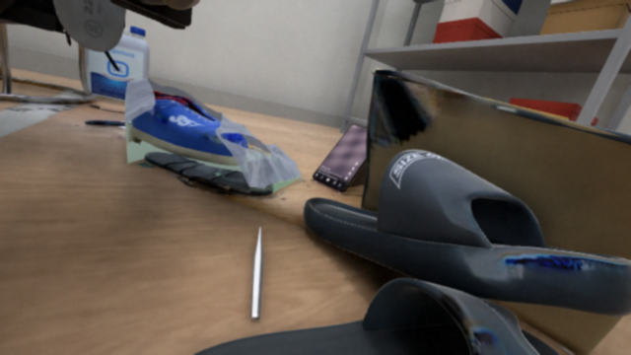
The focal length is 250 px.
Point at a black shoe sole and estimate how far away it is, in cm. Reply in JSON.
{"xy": [232, 185], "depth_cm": 37.9}
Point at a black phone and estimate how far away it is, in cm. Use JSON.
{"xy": [347, 165], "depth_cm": 51.6}
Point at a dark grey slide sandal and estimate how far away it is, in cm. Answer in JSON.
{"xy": [437, 228], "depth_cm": 17.0}
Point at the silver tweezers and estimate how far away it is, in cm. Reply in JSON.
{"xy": [259, 248], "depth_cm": 24.4}
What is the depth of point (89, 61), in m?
0.840
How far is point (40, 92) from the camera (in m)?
0.770
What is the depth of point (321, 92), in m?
2.006
